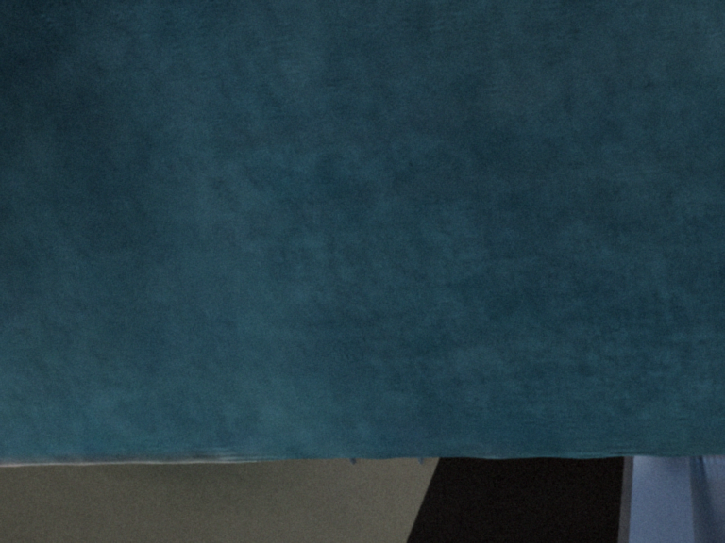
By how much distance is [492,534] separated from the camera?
0.589 metres

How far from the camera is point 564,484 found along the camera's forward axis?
2.065 feet

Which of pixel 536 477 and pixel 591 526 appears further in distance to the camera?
pixel 536 477

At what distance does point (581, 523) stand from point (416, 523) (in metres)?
0.115

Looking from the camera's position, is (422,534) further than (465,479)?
No

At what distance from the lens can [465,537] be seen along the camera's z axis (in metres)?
0.589

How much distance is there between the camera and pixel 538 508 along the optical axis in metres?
0.608

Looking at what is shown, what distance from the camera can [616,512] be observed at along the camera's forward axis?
0.594 metres

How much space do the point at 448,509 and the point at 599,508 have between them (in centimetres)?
10.7

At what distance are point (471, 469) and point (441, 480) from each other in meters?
0.026

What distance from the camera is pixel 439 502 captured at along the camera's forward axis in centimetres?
62.7

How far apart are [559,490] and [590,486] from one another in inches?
0.90

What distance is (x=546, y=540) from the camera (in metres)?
0.577

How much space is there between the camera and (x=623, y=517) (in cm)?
64.8

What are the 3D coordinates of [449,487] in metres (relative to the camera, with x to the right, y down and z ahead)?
(0.066, 0.163, 0.642)

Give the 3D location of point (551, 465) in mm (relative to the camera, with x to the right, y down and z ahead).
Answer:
(145, 149, 652)

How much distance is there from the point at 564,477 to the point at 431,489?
0.099 m

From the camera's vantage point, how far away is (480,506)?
0.617 metres

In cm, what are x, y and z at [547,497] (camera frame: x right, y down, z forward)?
(13.5, 16.4, 61.8)
